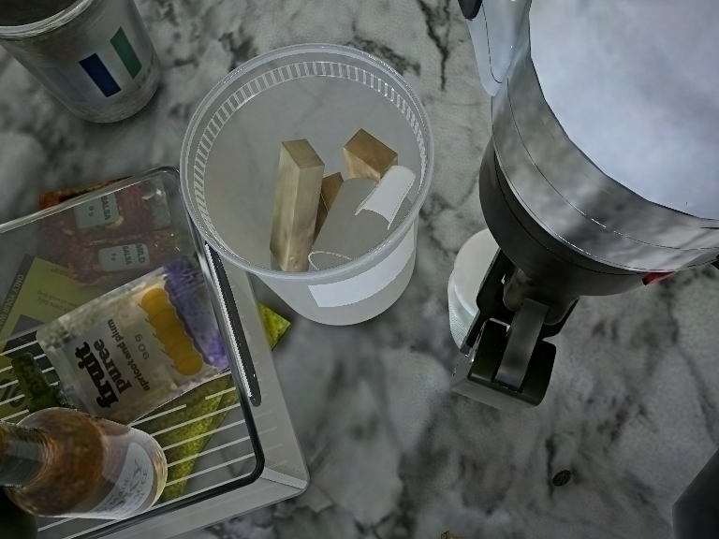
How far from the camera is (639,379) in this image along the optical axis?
0.484 metres

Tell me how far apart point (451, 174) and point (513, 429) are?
0.157m

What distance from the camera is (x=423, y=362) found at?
1.641 ft

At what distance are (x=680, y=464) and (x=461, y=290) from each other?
16.4 centimetres

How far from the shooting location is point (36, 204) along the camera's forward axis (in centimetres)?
56.1

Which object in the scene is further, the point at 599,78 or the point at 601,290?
the point at 601,290

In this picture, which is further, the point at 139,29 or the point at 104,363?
the point at 139,29

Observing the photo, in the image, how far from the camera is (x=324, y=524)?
1.569 feet

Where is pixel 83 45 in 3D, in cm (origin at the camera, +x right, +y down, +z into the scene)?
(-15.1, -12.3, 48.5)

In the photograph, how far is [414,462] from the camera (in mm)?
483

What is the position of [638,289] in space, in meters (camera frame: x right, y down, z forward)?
(0.158, 0.011, 0.500)

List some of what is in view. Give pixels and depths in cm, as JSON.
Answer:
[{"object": "brown sauce bottle", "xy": [50, 446], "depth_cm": 37.5}, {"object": "wooden block", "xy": [290, 215], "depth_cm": 48.1}, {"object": "silver container", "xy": [111, 59], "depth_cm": 51.0}]

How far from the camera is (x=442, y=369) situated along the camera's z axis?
19.60 inches

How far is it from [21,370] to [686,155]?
0.411m

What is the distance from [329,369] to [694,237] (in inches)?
12.67

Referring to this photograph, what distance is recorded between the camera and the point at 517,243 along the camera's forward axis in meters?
0.276

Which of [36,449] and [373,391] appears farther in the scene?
[373,391]

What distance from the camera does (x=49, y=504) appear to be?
38.7 centimetres
